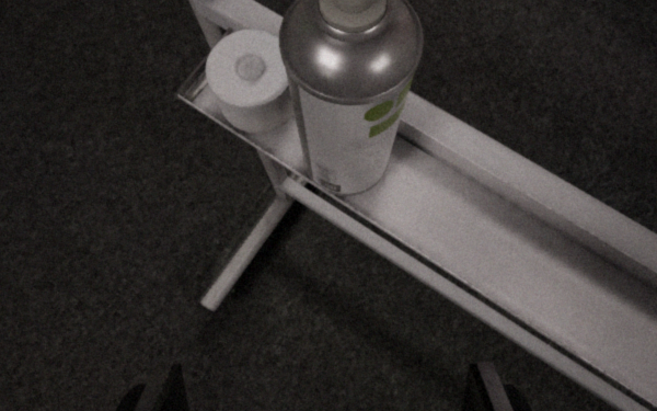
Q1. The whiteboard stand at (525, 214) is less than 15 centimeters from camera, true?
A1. No.

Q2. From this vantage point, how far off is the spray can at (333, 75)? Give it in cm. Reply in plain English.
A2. That's 18.8 centimeters.

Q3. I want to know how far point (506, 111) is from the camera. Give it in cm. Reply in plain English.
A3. Approximately 107.1 centimeters.

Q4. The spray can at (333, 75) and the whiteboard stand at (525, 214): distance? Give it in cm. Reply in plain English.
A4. I get 20.7 centimeters.

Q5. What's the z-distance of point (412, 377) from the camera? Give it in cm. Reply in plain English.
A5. I'd say 91.5 centimeters.

